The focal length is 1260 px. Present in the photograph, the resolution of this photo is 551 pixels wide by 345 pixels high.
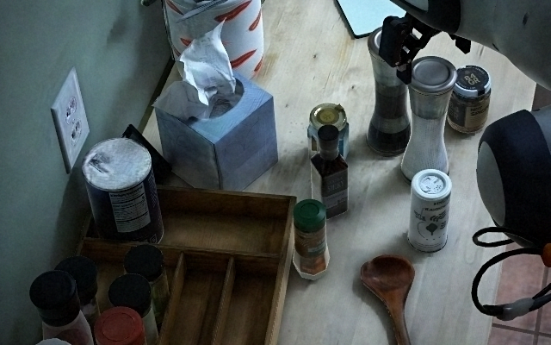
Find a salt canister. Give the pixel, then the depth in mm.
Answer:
(133, 198), 1557 mm

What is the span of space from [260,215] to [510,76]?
17.43 inches

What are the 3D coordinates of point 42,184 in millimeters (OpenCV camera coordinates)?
(-276, 14, 1496)

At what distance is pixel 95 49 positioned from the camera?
1.586 metres

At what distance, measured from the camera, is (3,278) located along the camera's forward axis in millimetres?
1431

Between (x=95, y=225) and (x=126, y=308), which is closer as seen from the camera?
(x=126, y=308)

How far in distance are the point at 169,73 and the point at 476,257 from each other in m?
0.546

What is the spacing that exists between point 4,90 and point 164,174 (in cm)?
41.3

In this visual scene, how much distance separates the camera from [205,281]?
1.614 metres

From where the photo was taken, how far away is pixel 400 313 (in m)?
1.565

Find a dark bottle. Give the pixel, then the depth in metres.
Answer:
(334, 174), 1.615 metres

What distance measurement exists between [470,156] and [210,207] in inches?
14.46

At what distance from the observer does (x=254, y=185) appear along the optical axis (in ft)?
5.657

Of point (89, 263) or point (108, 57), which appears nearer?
point (89, 263)

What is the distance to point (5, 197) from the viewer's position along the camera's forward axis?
4.587 ft

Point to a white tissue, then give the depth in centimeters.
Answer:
(189,92), 157.9 centimeters

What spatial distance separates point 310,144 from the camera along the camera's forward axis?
5.654ft

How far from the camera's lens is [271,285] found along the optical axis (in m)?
1.606

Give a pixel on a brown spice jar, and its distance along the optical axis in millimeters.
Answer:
(462,112), 1734 millimeters

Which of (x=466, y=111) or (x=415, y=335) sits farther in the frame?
(x=466, y=111)

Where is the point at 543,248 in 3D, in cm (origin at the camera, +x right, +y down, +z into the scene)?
(20.2, 5.7, 95.1)
